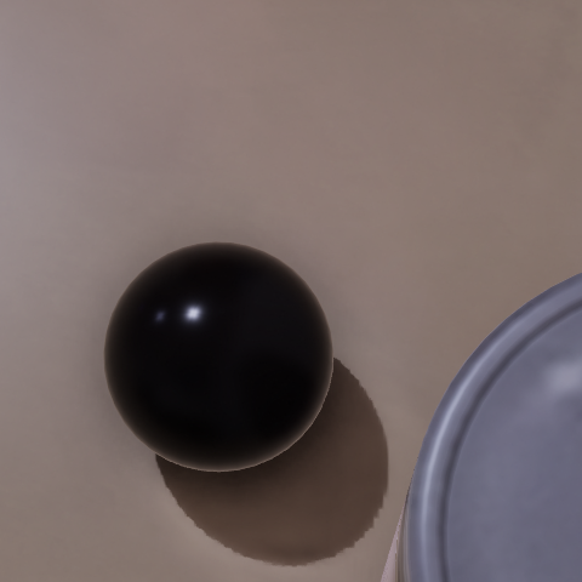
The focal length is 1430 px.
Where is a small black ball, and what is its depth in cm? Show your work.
Position in the image: (257, 353)
Opposite edges: (103, 356), (333, 356)
Apparent span = 333 - 103 = 230 px
Physical span ≈ 4.7 cm
Distance = focal length · physical span / apparent span = 1430 · 4.7 / 230 = 29.2 cm
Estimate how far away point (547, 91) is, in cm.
34.3
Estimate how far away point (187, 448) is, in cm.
28.6
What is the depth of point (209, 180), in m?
0.341
